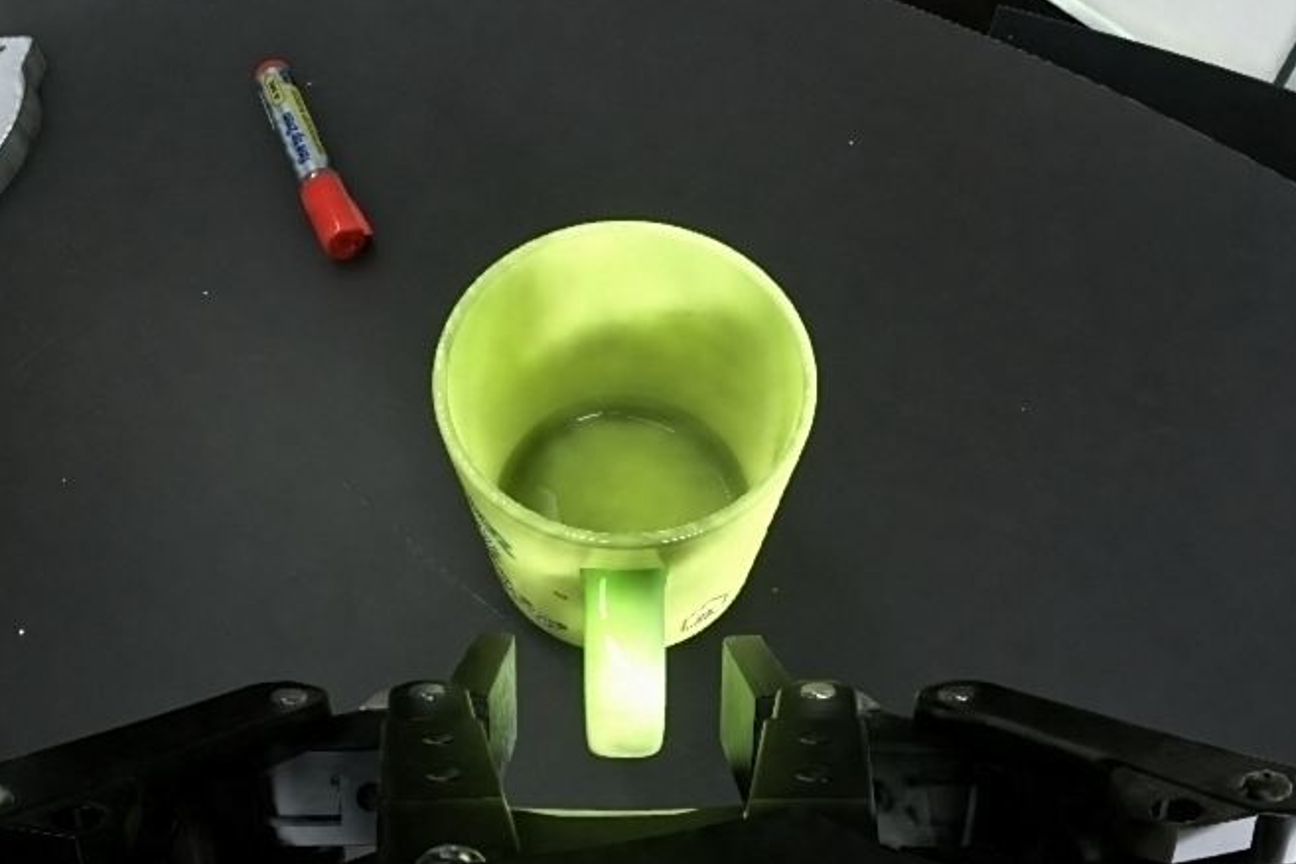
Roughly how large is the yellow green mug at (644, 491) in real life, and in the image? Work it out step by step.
Real size ≈ 8.2 cm
Edge pixels: (434, 401), (761, 542)
Size in the image = √((761 − 434)² + (542 − 401)²) = 356 px
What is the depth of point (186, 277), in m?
0.330
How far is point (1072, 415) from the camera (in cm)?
28.9
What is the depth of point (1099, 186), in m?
0.359
